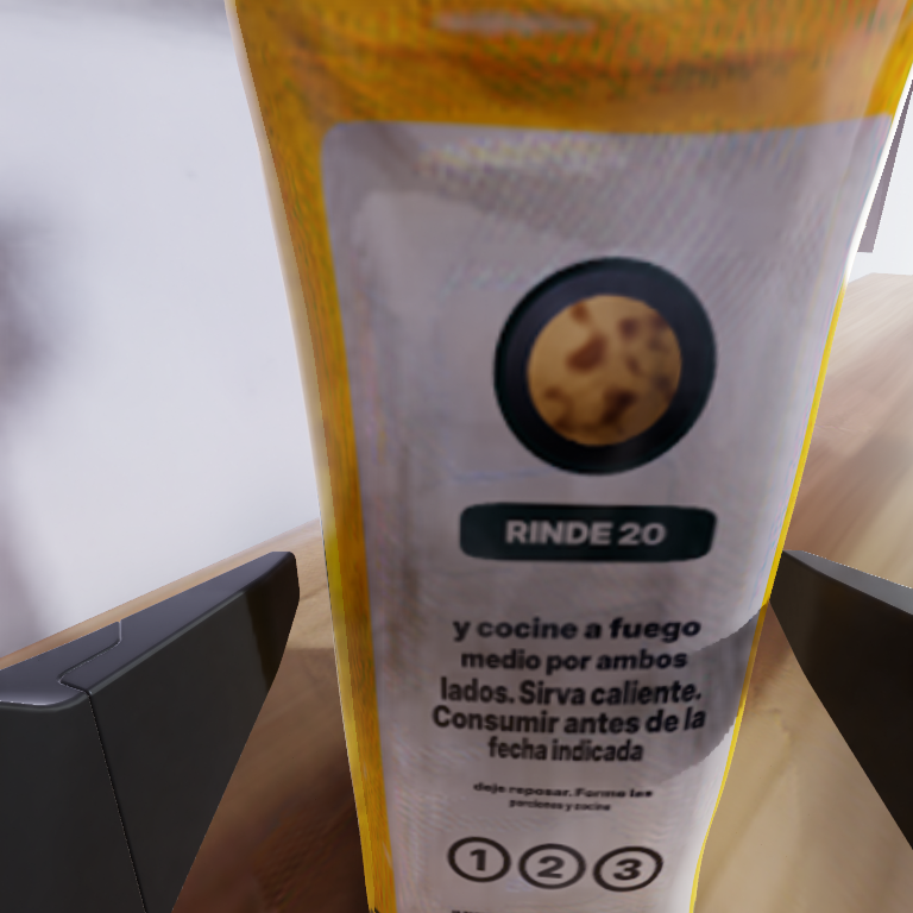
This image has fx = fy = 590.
Between the spot at column 775, row 661 and the spot at column 37, row 347, the closer to the fingers is the spot at column 775, row 661.
The left/right gap between the gripper fingers and the spot at column 855, row 480 measures eight inches right.
